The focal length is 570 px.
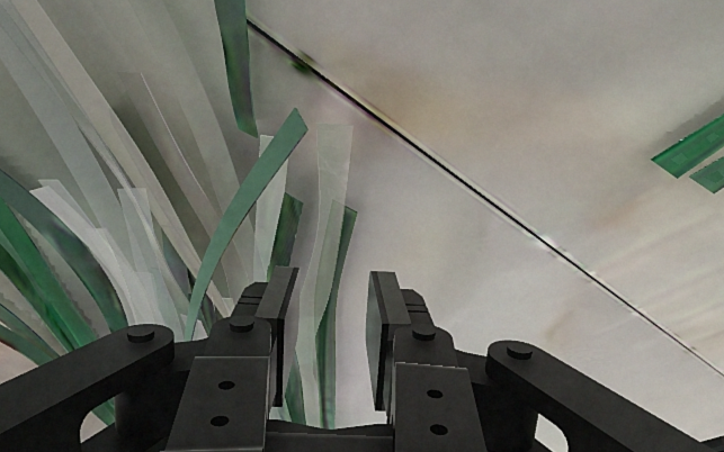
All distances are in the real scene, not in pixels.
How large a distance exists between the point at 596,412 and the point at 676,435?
12mm

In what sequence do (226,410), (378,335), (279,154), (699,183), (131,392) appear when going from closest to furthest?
(226,410) → (131,392) → (378,335) → (279,154) → (699,183)

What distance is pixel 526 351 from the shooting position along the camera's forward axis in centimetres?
10.9

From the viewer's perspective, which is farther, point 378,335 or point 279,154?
point 279,154

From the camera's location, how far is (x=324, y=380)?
289 millimetres

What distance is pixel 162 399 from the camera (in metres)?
0.11

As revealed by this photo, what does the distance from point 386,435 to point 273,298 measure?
2.13 inches

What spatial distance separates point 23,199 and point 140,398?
0.434 ft

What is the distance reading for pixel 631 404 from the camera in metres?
0.10

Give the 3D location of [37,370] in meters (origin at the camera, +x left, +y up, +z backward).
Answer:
(0.054, -0.024, -0.094)

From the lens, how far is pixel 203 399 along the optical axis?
8.0 centimetres

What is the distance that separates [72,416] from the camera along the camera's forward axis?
8.9 centimetres

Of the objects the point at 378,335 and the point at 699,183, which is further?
the point at 699,183

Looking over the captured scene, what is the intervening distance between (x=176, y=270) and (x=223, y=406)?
0.17m

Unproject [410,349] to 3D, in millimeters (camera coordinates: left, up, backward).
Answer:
(-9, -24, -110)

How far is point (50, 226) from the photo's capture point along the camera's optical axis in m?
0.21

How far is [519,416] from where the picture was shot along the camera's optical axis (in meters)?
0.11
